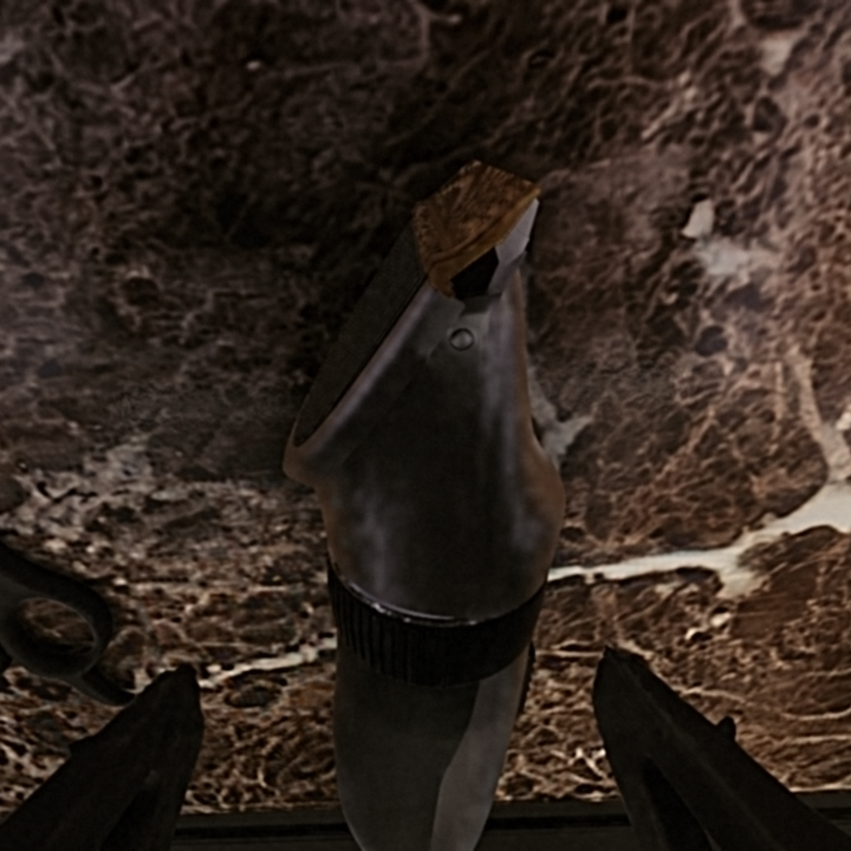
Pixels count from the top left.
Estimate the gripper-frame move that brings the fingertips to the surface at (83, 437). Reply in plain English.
65 mm left, 34 mm up and 34 mm forward in the hand's frame.
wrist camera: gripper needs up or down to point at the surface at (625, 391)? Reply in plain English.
Nudge it up.
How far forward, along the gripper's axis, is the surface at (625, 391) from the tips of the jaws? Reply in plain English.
31 mm forward.
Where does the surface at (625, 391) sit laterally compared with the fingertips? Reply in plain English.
Approximately 46 mm right.
